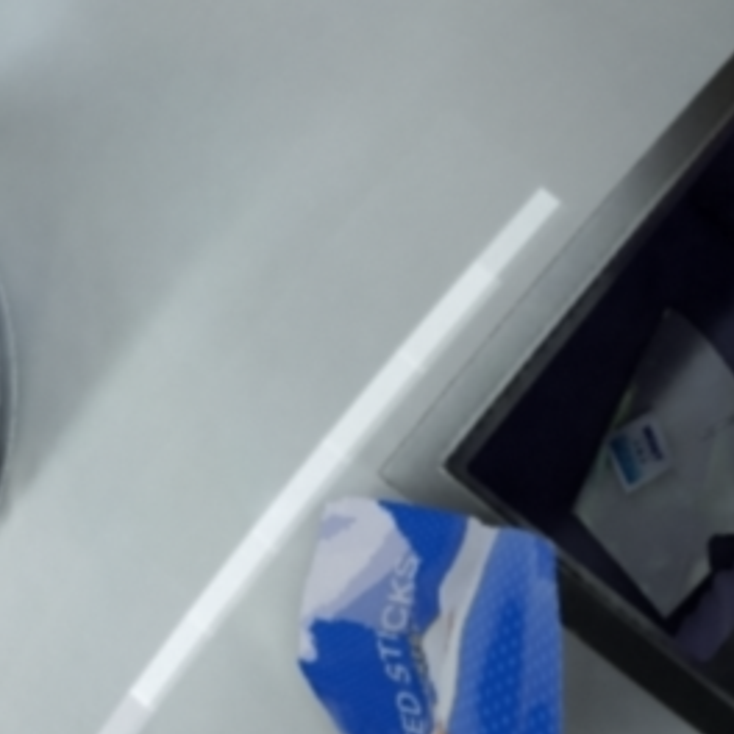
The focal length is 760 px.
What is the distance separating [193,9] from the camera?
319 mm

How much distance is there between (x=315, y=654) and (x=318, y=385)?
3.91 inches

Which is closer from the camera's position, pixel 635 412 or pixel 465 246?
pixel 465 246

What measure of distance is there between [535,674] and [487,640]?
0.016 meters

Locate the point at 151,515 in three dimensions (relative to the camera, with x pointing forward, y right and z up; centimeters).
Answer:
(29.2, -8.7, -5.7)

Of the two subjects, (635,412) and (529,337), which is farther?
(635,412)

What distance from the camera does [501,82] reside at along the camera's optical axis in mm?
289

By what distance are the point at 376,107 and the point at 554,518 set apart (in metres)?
0.426

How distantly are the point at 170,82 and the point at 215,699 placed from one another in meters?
0.260

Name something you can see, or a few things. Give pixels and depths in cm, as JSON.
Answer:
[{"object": "flat paper sheet", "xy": [724, 468], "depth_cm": 58.5}, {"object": "blue snack bag", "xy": [396, 618], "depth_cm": 22.3}]

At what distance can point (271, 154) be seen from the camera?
30.2cm

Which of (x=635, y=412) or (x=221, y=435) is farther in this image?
(x=635, y=412)

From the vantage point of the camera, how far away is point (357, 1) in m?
0.305

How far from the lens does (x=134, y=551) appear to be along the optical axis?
291 millimetres

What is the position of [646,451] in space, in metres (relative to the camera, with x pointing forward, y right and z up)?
(0.588, 0.229, -0.069)

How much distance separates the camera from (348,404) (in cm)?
28.3

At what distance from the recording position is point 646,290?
2.062ft

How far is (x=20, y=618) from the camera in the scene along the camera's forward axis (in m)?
0.298
